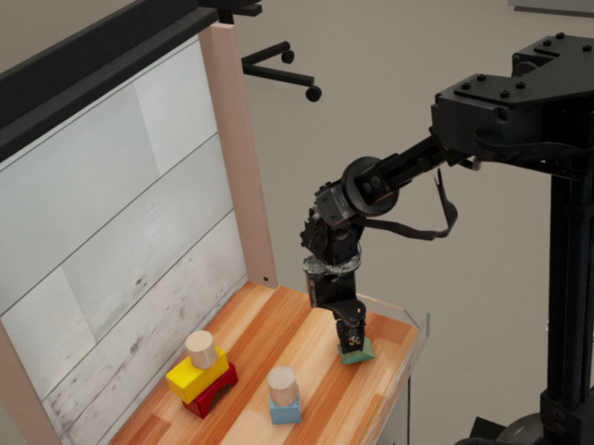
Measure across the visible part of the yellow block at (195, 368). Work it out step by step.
True size ≈ 3.9 cm
Opposite edges: (186, 358), (210, 385)
Size in the image = √((210 - 186)² + (385 - 358)²) = 36 px
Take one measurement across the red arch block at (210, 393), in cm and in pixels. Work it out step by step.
True size ≈ 6.4 cm
Opposite edges: (190, 411), (236, 373)
Size in the image = √((236 - 190)² + (411 - 373)²) = 60 px
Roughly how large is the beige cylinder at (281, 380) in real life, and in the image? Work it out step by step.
True size ≈ 4.1 cm
Opposite edges: (279, 366), (286, 406)
Size in the image = √((286 - 279)² + (406 - 366)²) = 41 px
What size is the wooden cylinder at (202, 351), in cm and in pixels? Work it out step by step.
True size ≈ 4.0 cm
Opposite edges: (196, 331), (207, 368)
Size in the image = √((207 - 196)² + (368 - 331)²) = 39 px
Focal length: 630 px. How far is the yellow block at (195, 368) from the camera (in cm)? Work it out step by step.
Depth = focal length · true size / size in the image = 630 · 3.9 / 36 = 68.2 cm
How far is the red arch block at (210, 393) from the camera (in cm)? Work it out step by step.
Depth = focal length · true size / size in the image = 630 · 6.4 / 60 = 67.2 cm
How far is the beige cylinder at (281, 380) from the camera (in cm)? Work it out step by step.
Depth = focal length · true size / size in the image = 630 · 4.1 / 41 = 63.0 cm
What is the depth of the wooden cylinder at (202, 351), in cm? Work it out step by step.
Depth = focal length · true size / size in the image = 630 · 4.0 / 39 = 64.6 cm
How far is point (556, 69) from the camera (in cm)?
32.1
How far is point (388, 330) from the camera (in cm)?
75.4
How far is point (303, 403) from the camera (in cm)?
68.5
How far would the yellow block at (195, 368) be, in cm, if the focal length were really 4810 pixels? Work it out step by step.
Depth = focal length · true size / size in the image = 4810 · 3.9 / 36 = 521.1 cm
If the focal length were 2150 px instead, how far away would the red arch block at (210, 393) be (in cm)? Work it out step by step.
Depth = focal length · true size / size in the image = 2150 · 6.4 / 60 = 229.3 cm
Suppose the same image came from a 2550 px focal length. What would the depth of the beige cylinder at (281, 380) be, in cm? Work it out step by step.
Depth = focal length · true size / size in the image = 2550 · 4.1 / 41 = 255.0 cm
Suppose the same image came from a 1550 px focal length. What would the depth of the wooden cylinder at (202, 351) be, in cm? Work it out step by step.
Depth = focal length · true size / size in the image = 1550 · 4.0 / 39 = 159.0 cm
